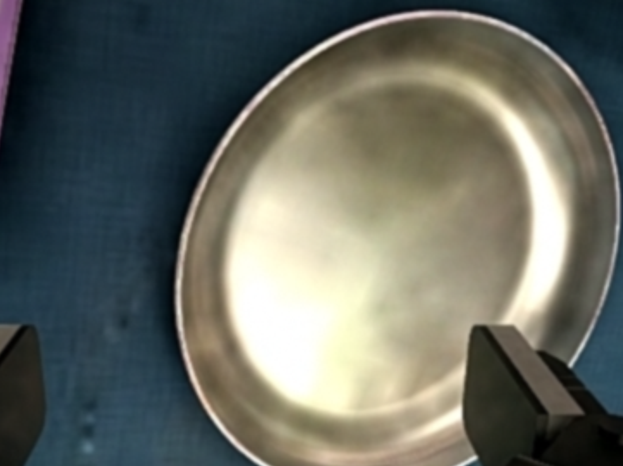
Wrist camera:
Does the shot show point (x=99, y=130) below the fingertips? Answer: No.
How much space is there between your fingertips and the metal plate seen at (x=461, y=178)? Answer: 109 mm.
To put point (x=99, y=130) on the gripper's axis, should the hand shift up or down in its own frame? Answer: Up.
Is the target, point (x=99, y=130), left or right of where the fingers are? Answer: Left.
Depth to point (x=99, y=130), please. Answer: 193 mm.
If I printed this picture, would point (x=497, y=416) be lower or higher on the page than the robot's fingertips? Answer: Lower.
